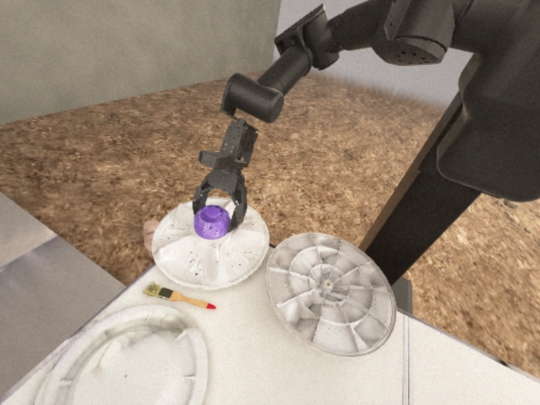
**Estimate the distance from the camera to the grey washing machine pulsator near x=335, y=281. Round it. Don't use digits.**
Fifty-seven centimetres.

**Estimate the real-world distance between the white pulsator near x=176, y=250 and the brush near x=159, y=291. Round it. Don't use digits.**
Ten centimetres.

**Please determine whether the white pulsator near x=176, y=250 is closer to the camera than the point at x=397, y=287. (yes/no)**
Yes.

**ok so the point at x=339, y=198 and the point at x=395, y=401, which one is further away from the camera in this shot**
The point at x=339, y=198.

**Which is closer to the camera if you compare the point at x=486, y=379 and the point at x=180, y=190?**
The point at x=486, y=379.

